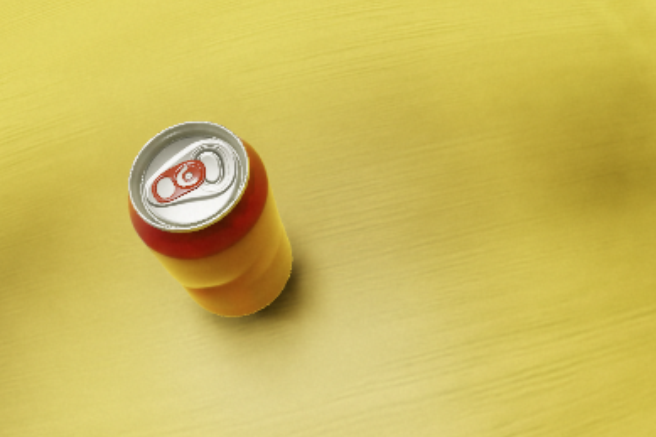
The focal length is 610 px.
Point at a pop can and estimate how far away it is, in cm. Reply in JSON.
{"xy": [206, 235], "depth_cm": 24.6}
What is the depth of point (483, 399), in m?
0.33
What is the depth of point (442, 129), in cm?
38.5
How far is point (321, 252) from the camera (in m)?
0.36
